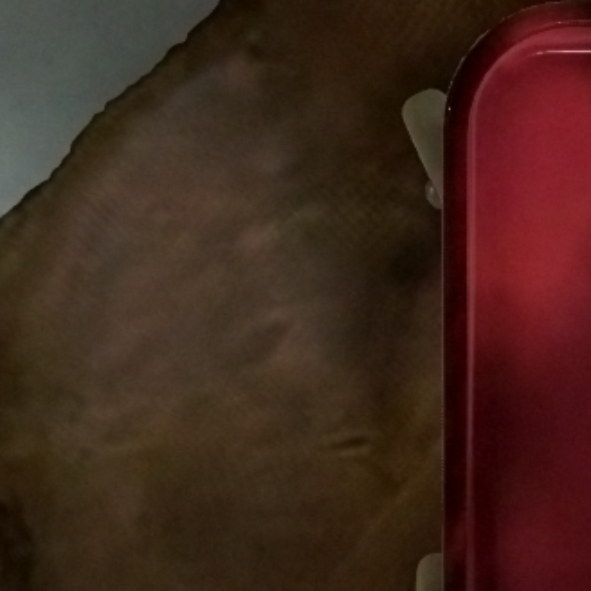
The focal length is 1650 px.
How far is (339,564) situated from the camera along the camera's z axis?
213 mm

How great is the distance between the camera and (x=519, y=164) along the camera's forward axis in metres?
0.17

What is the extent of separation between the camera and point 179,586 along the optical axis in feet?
0.68

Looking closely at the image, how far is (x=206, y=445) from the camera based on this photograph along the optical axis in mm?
208

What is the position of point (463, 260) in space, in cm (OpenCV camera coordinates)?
(1.6, -0.3, 15.2)

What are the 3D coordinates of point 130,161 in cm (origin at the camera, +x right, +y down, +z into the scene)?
(-1.9, -1.5, 19.1)

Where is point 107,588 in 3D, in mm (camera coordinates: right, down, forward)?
(-23, 36, 206)

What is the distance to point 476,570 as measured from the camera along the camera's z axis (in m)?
0.18

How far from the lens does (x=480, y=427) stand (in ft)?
0.57

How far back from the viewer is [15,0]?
241 mm

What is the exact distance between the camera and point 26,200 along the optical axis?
0.637 feet

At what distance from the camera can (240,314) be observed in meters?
0.20
